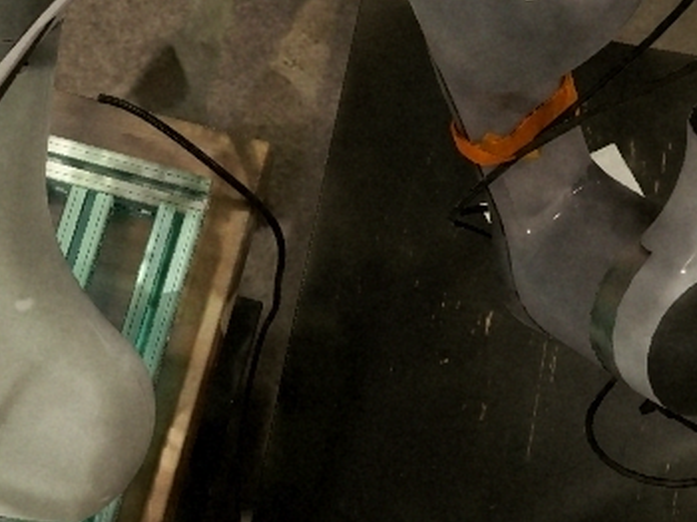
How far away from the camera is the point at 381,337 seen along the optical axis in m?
1.356

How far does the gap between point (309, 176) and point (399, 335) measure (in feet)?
1.656

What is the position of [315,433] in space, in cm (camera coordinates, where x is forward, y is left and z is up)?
(132.3, 3.4, -17.9)

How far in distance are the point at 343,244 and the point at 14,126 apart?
0.868m

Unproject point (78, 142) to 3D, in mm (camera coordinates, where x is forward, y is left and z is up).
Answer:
(1064, 226, 100)

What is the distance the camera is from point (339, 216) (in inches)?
54.75

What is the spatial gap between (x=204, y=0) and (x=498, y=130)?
4.159 feet

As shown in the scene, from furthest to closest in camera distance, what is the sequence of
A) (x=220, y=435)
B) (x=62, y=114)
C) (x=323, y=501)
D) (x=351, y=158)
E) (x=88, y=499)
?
(x=220, y=435), (x=351, y=158), (x=323, y=501), (x=62, y=114), (x=88, y=499)

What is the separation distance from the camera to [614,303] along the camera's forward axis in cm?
67.8

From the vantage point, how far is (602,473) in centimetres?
133.0

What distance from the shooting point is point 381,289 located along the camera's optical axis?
4.497 feet

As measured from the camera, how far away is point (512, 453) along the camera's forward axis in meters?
1.330

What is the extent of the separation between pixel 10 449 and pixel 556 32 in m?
0.299

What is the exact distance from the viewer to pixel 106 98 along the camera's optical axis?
1019 millimetres

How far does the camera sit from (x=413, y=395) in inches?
52.78

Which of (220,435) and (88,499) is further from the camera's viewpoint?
(220,435)

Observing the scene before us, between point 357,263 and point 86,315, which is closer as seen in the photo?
point 86,315

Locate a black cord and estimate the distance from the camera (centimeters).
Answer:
(277, 279), 121.5 centimeters
